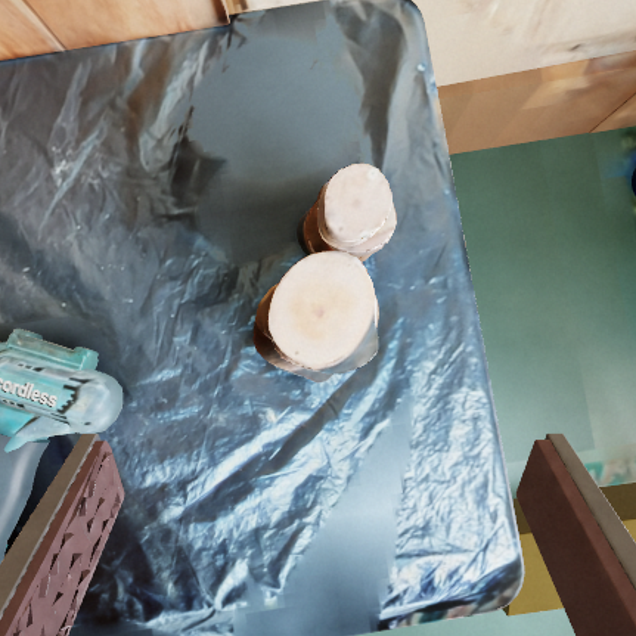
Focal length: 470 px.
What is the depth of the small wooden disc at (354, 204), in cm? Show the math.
True size ≈ 5.7 cm
Opposite edges: (354, 163), (354, 244)
Size in pixels = 244 − 163 = 81 px
Distance = focal length × true size ÷ size in pixels = 470 × 5.7 ÷ 81 = 33.1 cm
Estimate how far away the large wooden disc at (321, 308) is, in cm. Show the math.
True size ≈ 8.9 cm
Opposite edges: (319, 252), (324, 373)
Size in pixels = √((324 − 319)² + (373 − 252)²) = 121 px
Distance = focal length × true size ÷ size in pixels = 470 × 8.9 ÷ 121 = 34.6 cm
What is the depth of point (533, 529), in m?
0.105
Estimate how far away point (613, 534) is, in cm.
8.4
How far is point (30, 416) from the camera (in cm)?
35.3
